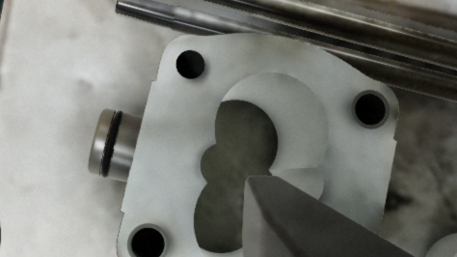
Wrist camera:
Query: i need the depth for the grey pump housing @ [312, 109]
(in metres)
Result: 0.205
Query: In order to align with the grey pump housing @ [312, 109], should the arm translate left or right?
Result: right
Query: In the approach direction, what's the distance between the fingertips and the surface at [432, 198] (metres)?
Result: 0.172
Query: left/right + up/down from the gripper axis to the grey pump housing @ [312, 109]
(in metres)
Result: 0.059 to the right and 0.032 down
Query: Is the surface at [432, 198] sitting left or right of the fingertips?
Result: right
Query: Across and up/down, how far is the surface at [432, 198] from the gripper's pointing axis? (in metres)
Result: 0.134 to the right and 0.093 down
